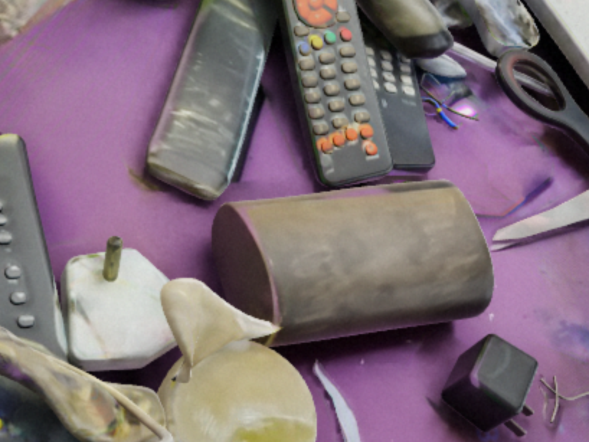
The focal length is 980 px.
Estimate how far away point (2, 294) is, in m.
0.38
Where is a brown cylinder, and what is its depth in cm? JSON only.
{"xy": [274, 272], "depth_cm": 40.4}
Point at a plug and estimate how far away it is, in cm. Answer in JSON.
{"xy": [118, 320], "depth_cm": 39.5}
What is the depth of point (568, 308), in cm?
52.7
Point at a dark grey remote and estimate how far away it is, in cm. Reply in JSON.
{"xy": [326, 91], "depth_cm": 50.3}
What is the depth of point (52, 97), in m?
0.46
